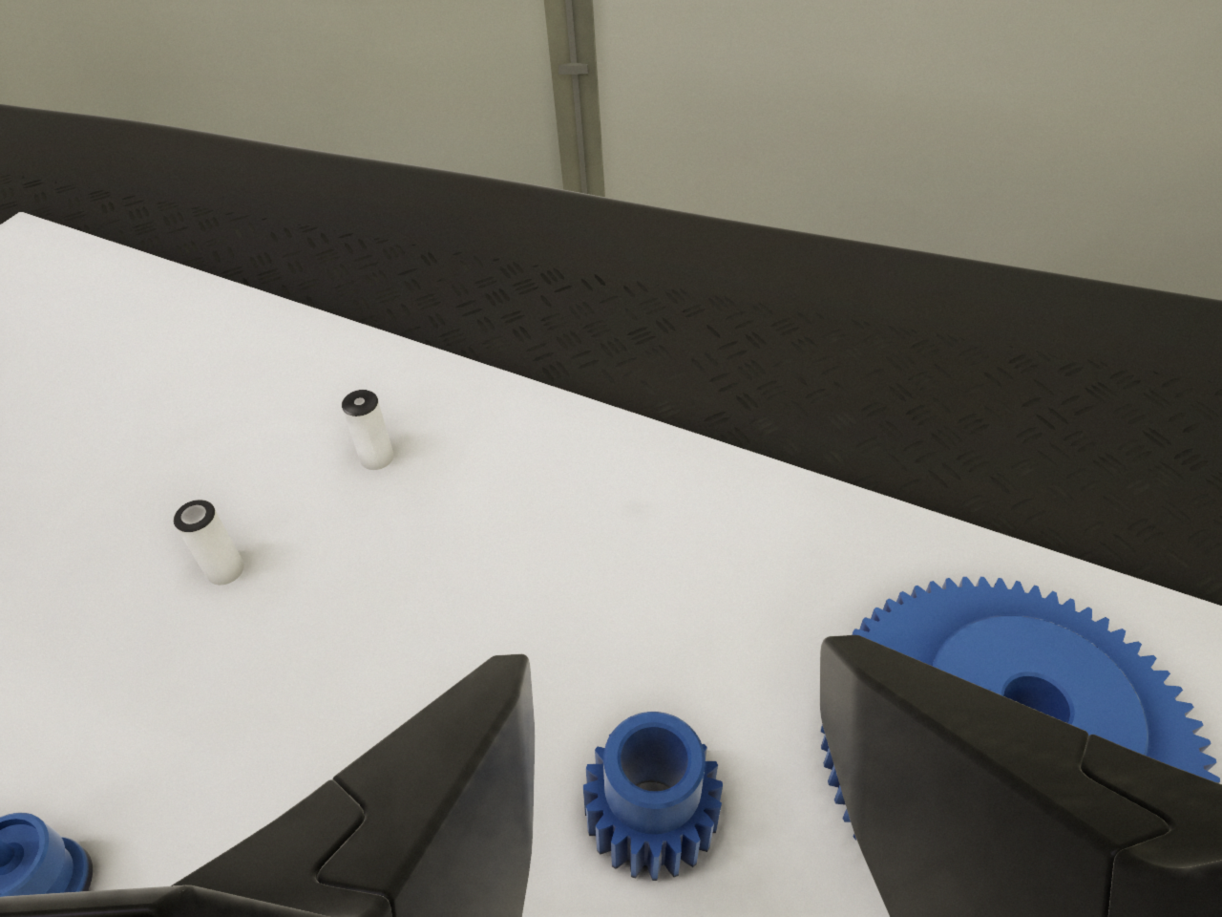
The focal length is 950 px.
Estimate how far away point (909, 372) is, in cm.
24.1
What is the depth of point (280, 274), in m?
0.272
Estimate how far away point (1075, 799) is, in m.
0.063
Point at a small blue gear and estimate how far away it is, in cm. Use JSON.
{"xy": [623, 764], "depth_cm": 15.3}
